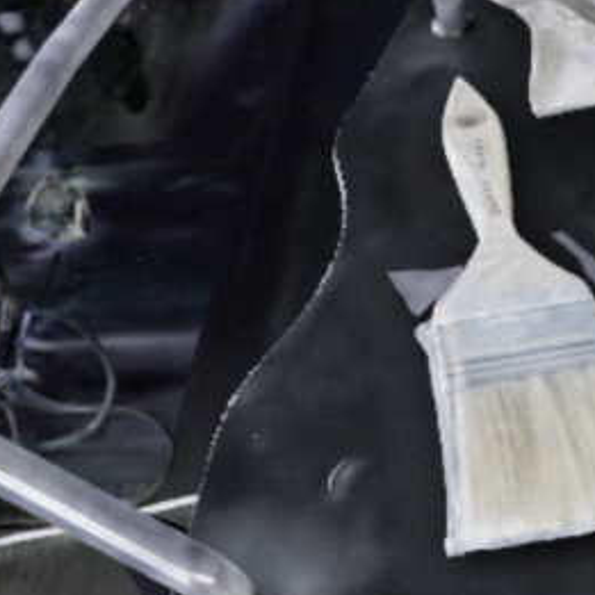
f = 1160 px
Question: I'd like to know the distance between the paint brush at (577, 436) and the point at (564, 64). (Unit: centimetres)
Answer: 16.8cm

Question: hey which is further back, the point at (137, 121) or the paint brush at (577, 436)
Answer: the point at (137, 121)

Question: camera to the point at (564, 64) distance pls
(Unit: centimetres)
Answer: 42.5cm

